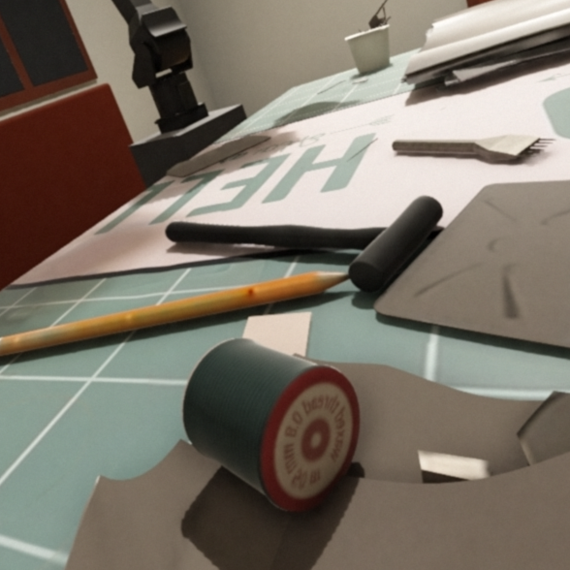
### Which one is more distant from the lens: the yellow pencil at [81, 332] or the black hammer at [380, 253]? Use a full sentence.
Comparing the black hammer at [380, 253] and the yellow pencil at [81, 332], the more distant object is the yellow pencil.

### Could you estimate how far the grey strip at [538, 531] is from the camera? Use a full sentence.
In camera coordinates, the grey strip at [538, 531] has a depth of 7.9 centimeters.

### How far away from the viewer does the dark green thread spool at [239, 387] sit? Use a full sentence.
The range from the camera to the dark green thread spool at [239, 387] is 10.0 centimeters.

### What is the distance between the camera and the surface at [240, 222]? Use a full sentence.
The estimated depth of the surface at [240, 222] from the camera is 27.6 centimeters.

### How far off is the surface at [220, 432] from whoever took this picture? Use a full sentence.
The depth of the surface at [220, 432] is 10.0 centimeters.

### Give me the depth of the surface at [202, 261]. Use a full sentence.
The distance between the lens and the surface at [202, 261] is 24.3 centimeters.

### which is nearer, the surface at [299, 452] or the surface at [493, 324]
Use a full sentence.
From the camera's viewpoint, the closer of the surface at [299, 452] and the surface at [493, 324] is the surface at [299, 452].

